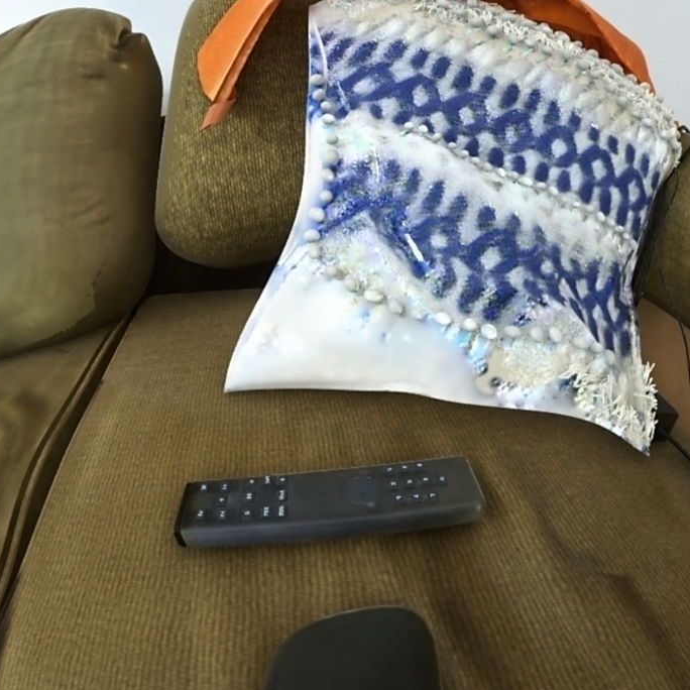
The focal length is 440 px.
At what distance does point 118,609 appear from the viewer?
0.180 metres

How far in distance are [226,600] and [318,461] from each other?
0.390ft

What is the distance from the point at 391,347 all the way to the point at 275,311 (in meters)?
0.094

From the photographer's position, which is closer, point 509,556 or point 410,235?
point 509,556

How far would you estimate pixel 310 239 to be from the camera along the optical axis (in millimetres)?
319

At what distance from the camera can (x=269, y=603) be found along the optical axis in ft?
0.614

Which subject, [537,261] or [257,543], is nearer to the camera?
[257,543]

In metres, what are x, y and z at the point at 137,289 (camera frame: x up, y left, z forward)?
(0.078, 0.261, 0.511)

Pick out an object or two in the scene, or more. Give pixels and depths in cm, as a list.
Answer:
- black remote control (315, 518): 22.0 cm

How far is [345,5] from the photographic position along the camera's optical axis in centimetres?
33.0

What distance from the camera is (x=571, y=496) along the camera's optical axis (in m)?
0.254

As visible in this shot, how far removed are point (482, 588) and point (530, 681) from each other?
59 mm

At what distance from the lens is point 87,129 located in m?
0.376

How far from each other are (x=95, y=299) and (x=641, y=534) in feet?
1.776

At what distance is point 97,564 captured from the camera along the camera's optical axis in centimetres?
21.0

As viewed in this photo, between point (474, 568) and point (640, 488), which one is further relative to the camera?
point (640, 488)

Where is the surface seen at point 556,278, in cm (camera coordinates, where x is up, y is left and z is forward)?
(5.5, -16.4, 31.2)

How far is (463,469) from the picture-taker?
0.247 meters
